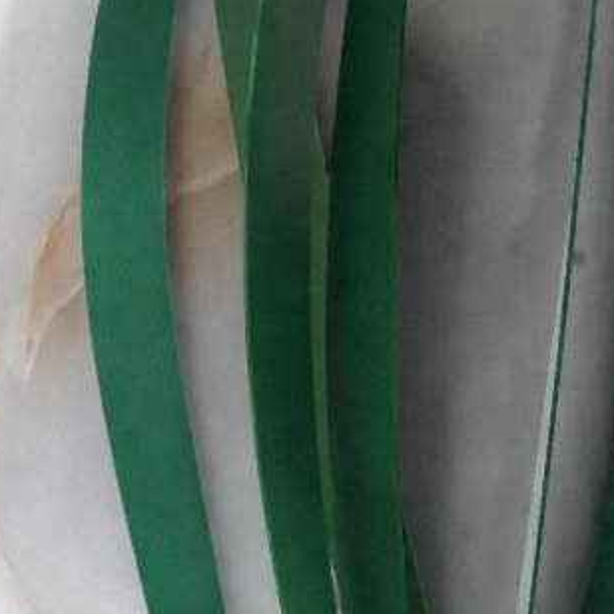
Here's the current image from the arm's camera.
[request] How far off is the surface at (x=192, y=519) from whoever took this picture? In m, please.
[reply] 0.107 m
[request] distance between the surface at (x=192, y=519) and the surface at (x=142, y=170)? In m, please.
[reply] 0.067 m
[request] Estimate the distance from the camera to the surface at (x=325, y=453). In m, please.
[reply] 0.086 m
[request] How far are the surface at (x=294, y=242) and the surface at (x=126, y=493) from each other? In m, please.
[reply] 0.059 m
